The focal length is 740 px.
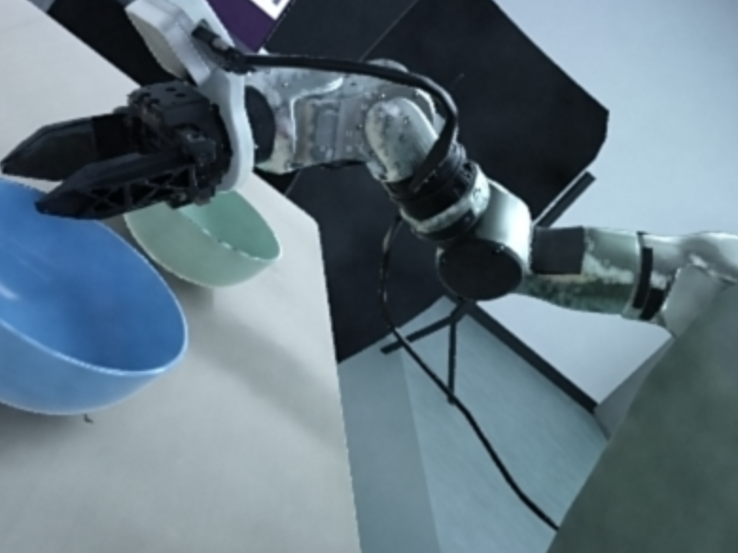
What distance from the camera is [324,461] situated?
0.498m

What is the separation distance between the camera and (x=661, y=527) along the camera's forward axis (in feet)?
1.387

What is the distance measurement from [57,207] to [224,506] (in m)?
0.174

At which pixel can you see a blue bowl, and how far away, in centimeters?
(86,351), 38.6 centimeters

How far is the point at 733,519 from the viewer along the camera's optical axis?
379 mm

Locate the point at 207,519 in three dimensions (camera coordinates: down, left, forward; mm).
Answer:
(122, 81, 369)

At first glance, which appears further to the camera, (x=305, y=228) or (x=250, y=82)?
(x=305, y=228)

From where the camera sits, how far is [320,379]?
0.597 metres

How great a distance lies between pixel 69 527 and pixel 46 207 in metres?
0.149

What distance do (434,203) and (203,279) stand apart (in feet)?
0.572

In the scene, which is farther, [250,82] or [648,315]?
[648,315]

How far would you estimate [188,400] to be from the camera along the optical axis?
17.29 inches

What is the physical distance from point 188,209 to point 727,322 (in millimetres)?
415

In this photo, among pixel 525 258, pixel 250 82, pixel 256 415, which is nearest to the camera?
pixel 250 82

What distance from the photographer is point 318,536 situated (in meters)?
0.426

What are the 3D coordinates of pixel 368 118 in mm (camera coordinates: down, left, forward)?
(-98, 1, 458)

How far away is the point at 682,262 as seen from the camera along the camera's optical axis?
53.4 cm

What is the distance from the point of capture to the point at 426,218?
518mm
